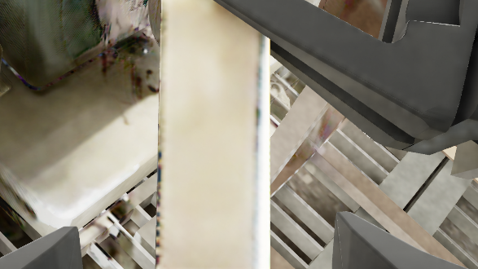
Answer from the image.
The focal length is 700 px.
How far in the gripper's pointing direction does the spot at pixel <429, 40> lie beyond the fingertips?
About 2.7 cm.
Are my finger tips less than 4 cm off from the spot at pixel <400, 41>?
No.
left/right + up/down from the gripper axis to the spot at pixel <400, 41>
Right by 4.1 cm and up by 3.2 cm.
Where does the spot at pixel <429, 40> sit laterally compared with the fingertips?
Right by 4.6 cm.
